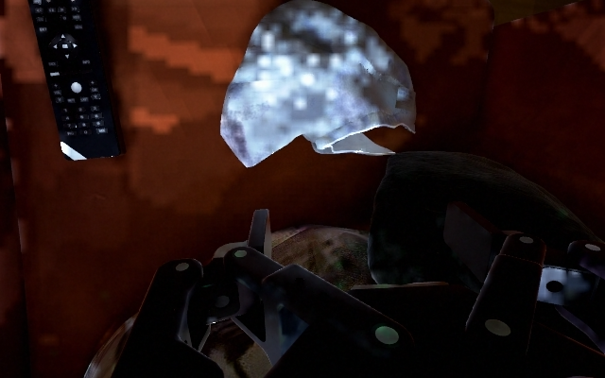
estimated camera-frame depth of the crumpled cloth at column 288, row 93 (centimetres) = 29.2
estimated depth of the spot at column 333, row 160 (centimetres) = 39.5
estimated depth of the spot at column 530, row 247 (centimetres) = 11.1
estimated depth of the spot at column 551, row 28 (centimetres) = 34.1
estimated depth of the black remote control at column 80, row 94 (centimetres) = 32.2
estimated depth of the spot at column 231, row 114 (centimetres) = 29.0
